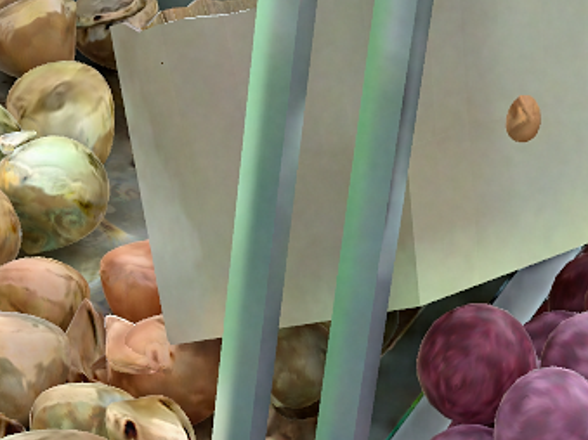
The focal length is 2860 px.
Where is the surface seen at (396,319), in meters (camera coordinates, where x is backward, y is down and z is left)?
(-2.115, 0.074, -0.076)

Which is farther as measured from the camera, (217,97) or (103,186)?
(103,186)

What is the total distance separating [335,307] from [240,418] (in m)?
0.116

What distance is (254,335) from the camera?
1657 mm

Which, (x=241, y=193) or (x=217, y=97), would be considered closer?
(x=241, y=193)

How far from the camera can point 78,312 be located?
2.062m

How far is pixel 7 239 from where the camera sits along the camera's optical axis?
214.0cm

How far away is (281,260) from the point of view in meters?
1.645

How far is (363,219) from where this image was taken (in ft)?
5.178

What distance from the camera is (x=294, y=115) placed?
158.1 centimetres

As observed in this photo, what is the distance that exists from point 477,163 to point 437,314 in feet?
1.053

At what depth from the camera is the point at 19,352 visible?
1.980 m

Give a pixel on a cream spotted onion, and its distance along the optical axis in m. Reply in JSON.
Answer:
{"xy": [47, 179], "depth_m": 2.164}

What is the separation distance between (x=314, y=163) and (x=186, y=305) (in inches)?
7.85

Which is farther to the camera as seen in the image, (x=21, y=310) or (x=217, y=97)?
(x=21, y=310)

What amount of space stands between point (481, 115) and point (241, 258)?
0.225m

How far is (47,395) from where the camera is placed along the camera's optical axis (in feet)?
6.425

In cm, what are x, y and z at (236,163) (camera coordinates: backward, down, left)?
(-187.7, -3.7, 3.8)
